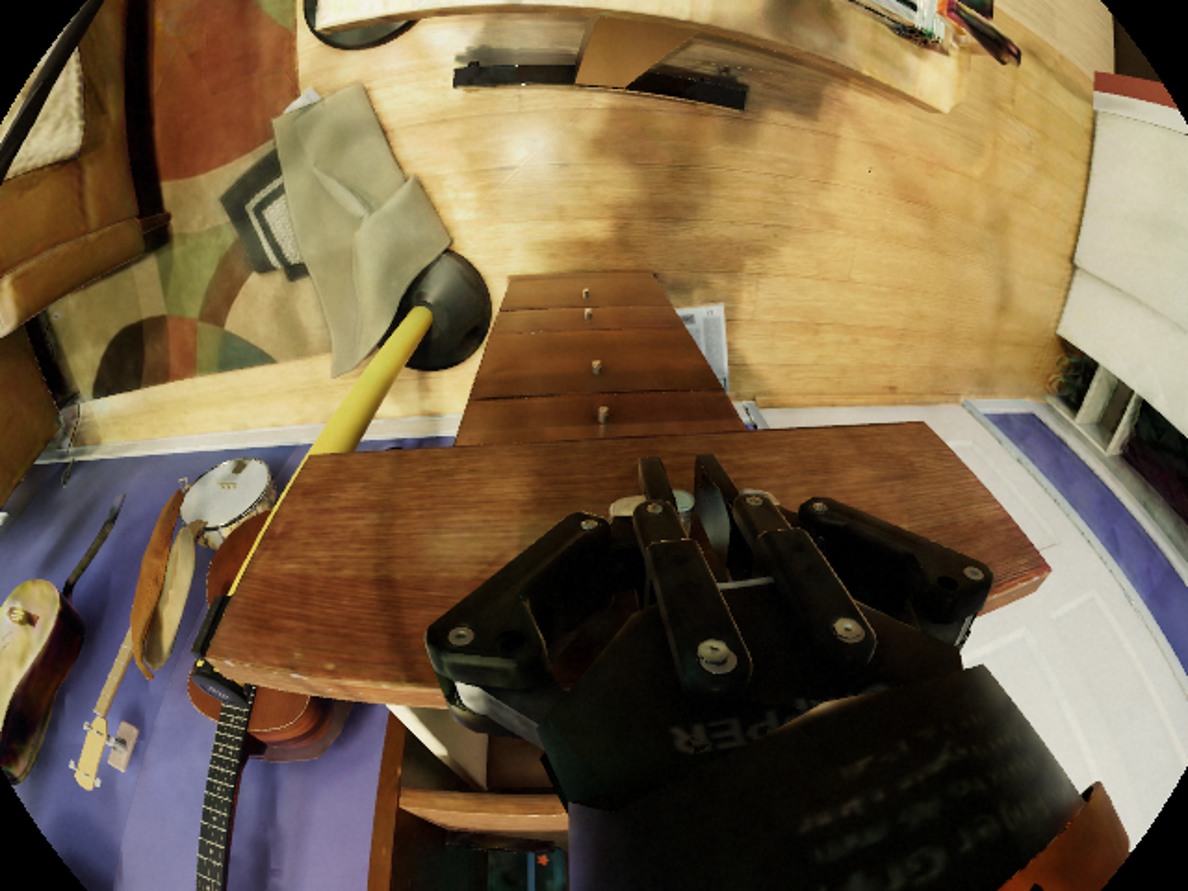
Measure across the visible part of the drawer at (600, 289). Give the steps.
Real span ≈ 35.3 cm
Edge pixels: (505, 293), (662, 287)
Span in pixels = √((662 − 505)² + (293 − 287)²) = 157 px
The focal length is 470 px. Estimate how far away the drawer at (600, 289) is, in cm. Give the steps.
Distance = focal length × real span / span in pixels = 470 × 35.3 / 157 = 105.7 cm
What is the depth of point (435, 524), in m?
0.17
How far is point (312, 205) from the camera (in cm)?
88.9
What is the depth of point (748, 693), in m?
0.07
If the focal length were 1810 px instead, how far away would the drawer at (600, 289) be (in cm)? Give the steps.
Distance = focal length × real span / span in pixels = 1810 × 35.3 / 157 = 407.0 cm
